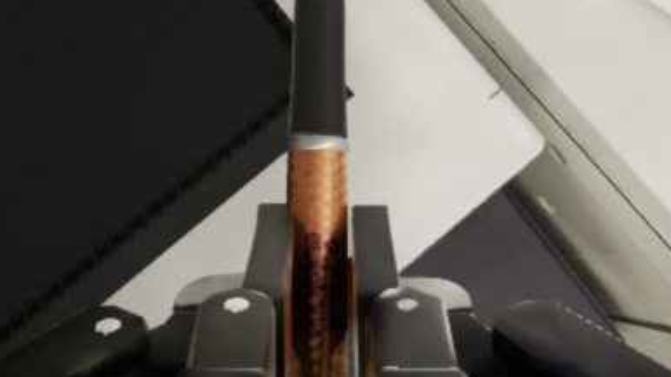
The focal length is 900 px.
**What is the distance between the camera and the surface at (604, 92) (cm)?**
30.5 cm

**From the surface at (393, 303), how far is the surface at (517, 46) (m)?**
0.190 m

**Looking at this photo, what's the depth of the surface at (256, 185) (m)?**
0.288 m

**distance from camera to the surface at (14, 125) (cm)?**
28.8 cm

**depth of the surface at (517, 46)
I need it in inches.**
12.2 in

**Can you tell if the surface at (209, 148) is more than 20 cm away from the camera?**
Yes

